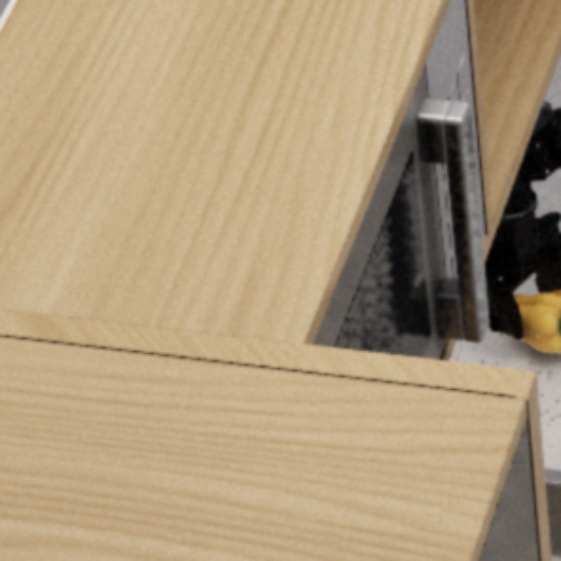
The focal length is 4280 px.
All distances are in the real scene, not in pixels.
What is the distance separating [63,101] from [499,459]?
41.0 cm

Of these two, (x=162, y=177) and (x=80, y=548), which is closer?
(x=80, y=548)

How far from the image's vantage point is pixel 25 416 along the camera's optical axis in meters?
2.306

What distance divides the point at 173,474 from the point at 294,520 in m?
0.076

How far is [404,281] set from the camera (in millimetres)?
2533

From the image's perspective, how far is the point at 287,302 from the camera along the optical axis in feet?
7.727

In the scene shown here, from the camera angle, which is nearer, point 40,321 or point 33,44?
point 40,321

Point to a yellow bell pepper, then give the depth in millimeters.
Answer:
[560, 323], 3300 millimeters

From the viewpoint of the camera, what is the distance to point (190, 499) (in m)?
2.245

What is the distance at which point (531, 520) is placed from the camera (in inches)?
91.53

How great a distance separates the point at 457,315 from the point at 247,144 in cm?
22.1

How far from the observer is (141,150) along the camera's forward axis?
8.095 feet

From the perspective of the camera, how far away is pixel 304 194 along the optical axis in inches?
95.42

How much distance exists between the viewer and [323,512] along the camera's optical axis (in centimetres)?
222.8

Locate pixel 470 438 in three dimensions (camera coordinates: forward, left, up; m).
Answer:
(2.259, -0.100, -0.083)

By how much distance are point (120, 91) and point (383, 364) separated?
29.6 centimetres

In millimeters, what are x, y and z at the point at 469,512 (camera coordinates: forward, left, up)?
(2217, -98, -120)

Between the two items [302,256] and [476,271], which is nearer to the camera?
[302,256]
